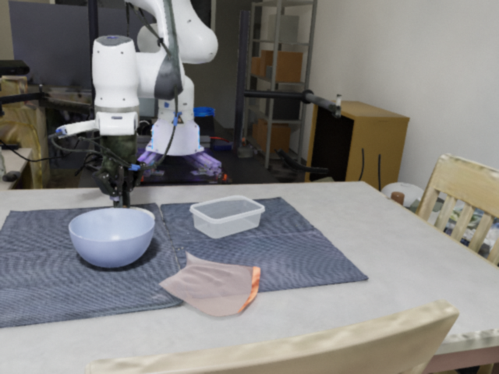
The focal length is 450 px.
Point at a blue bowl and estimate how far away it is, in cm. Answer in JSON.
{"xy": [132, 234], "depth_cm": 88.1}
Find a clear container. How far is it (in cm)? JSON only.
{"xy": [229, 222], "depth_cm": 95.0}
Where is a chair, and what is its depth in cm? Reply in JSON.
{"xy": [485, 194], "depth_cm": 110.6}
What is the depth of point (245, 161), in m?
1.640
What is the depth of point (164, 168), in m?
1.446
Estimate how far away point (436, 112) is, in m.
2.363
